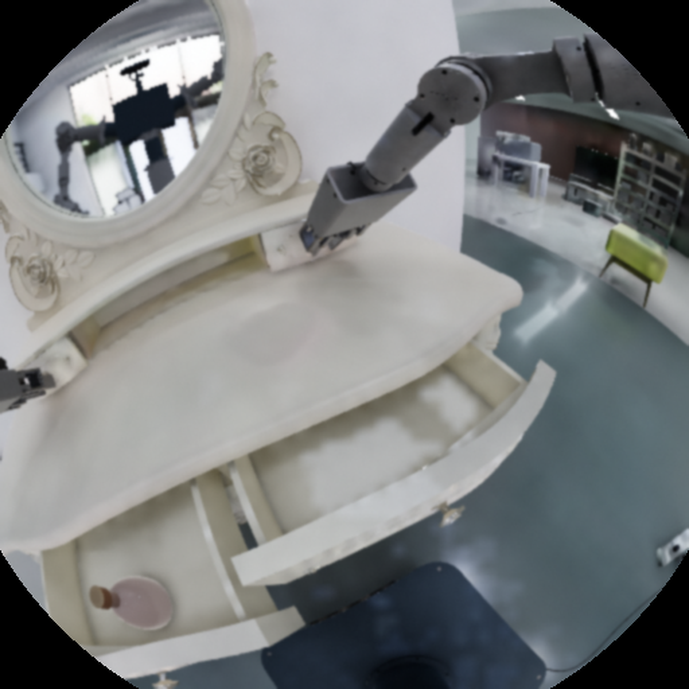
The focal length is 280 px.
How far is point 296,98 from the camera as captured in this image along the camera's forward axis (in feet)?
1.35

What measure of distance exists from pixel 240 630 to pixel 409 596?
1.661ft

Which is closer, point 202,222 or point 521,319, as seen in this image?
point 202,222

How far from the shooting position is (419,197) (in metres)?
0.71

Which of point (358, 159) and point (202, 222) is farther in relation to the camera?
point (358, 159)

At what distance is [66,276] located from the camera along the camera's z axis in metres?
0.33

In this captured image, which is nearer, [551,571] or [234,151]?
[234,151]

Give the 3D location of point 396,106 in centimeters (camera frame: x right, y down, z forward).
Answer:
(13.1, -60.1, 50.9)

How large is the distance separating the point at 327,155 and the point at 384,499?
2.134 ft

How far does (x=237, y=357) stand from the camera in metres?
0.31

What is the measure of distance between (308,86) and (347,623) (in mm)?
1171

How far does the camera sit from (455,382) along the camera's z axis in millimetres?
415

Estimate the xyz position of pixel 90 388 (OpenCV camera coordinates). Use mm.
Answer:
(-399, 69, 301)

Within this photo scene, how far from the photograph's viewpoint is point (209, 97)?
0.32 m

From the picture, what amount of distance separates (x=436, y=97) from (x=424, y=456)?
38.1 cm

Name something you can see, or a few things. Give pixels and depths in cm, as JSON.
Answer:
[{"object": "small pink bottle", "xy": [151, 588], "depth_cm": 18.5}]

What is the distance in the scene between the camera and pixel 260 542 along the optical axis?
208 mm

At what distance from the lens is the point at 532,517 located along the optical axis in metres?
0.67
